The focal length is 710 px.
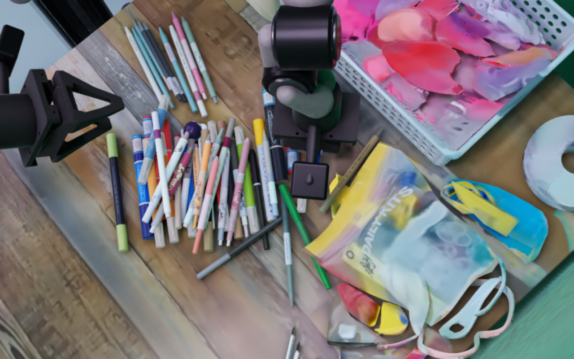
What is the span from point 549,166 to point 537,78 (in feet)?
0.384

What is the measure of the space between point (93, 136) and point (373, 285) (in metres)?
0.382

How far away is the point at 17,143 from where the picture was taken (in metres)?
0.736

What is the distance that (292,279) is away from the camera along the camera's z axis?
93.0 centimetres

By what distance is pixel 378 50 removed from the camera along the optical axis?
946mm

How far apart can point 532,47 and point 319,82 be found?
12.76 inches

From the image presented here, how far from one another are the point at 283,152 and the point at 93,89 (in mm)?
288

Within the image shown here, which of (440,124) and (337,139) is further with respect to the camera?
(440,124)

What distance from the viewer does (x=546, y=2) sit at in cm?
92.4

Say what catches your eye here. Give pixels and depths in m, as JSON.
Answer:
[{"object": "white plastic basket", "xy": [562, 44], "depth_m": 0.951}, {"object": "slim black pen", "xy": [254, 171], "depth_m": 0.971}, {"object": "zip bag", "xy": [429, 274], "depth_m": 0.872}, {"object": "teal pen", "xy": [136, 27], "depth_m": 1.050}, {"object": "green marker", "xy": [292, 205], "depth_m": 0.946}, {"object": "yellow flat strip", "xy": [495, 222], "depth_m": 0.911}]

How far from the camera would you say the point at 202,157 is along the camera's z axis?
0.948 m

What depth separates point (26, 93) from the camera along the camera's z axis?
747 mm

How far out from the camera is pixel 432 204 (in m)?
0.887

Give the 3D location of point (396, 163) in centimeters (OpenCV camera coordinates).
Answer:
(14.2, -2.1, 92.5)

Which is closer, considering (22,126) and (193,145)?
(22,126)

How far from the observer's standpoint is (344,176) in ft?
3.111

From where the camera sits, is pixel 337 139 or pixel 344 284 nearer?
pixel 337 139

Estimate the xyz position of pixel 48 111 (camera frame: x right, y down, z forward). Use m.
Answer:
(-0.239, -0.069, 0.715)
